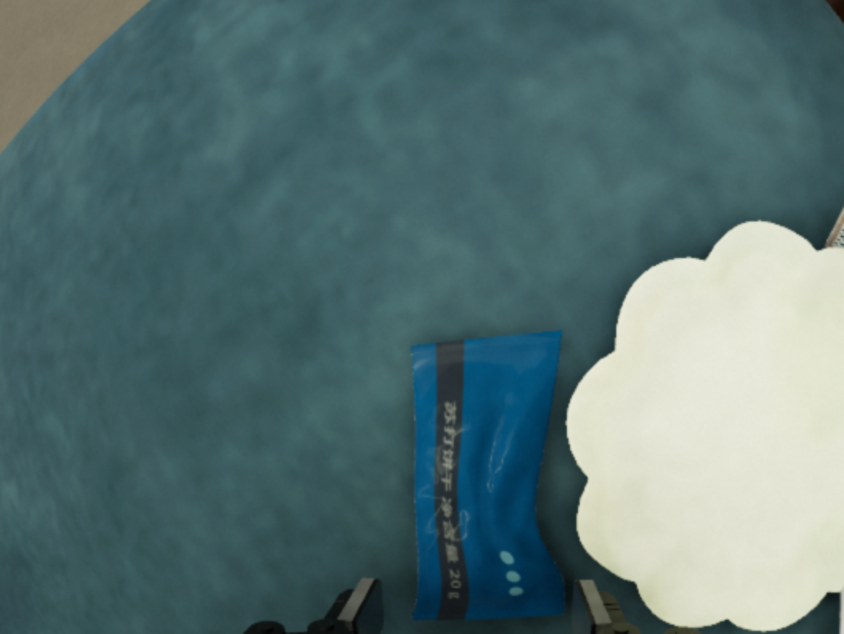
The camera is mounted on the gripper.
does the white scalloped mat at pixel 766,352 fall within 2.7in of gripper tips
no
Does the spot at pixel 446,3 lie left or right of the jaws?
left
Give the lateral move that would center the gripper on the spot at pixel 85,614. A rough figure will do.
10in to the left
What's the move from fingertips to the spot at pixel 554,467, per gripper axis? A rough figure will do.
1in to the right, 2in up, 1in forward
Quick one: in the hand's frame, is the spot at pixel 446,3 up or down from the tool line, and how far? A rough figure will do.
10in up
